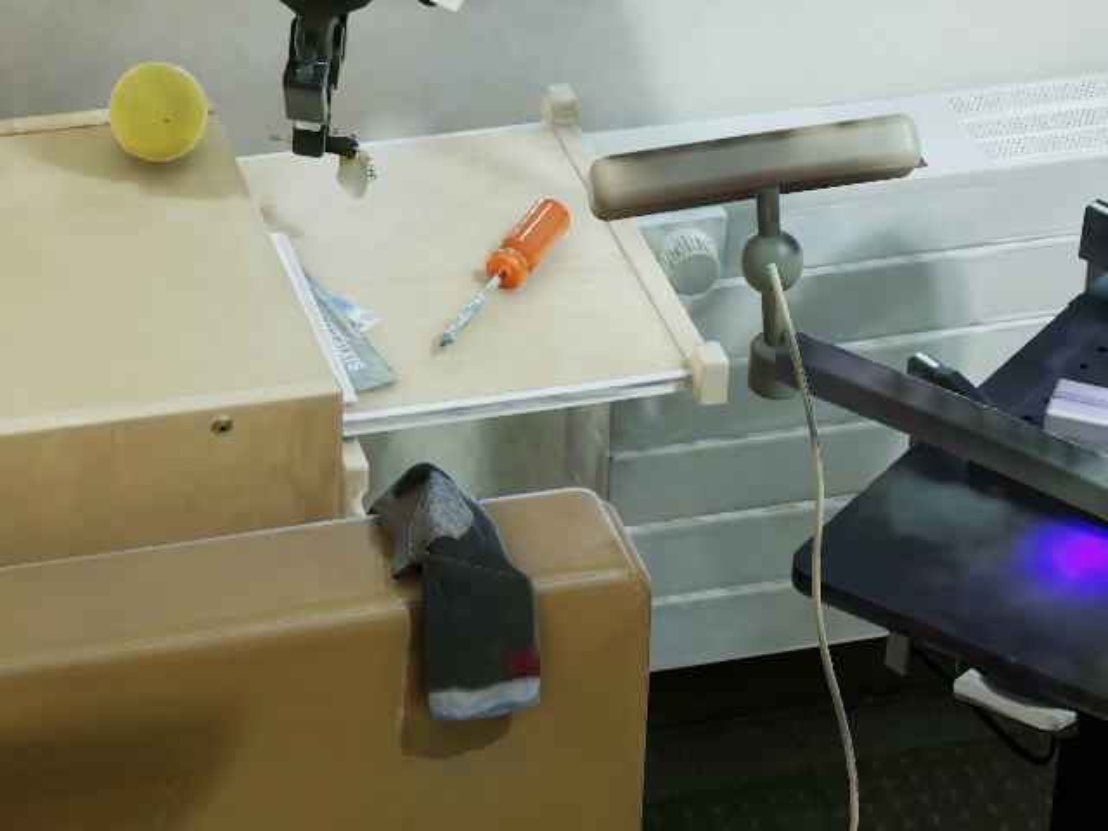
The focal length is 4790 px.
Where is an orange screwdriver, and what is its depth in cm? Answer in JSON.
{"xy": [520, 241], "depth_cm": 332.8}
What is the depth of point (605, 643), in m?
3.081
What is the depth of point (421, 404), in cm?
320.7
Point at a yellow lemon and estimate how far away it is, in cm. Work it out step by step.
Location: (149, 123)
Edge pixels: (158, 62), (158, 161)
Size in pixels = 161 - 62 = 99 px
True size ≈ 6.9 cm
Distance from the camera = focal length * true size / size in pixels = 4790 * 6.9 / 99 = 333.8 cm
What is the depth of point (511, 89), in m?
3.646
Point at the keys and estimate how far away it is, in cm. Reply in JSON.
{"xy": [355, 167], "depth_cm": 329.4}
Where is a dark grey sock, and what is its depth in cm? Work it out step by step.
Location: (463, 611)
Edge pixels: (423, 462), (500, 714)
Size in pixels = sqrt((500 - 423)^2 + (714 - 462)^2) = 264 px
True size ≈ 16.8 cm
Distance from the camera = focal length * true size / size in pixels = 4790 * 16.8 / 264 = 304.8 cm
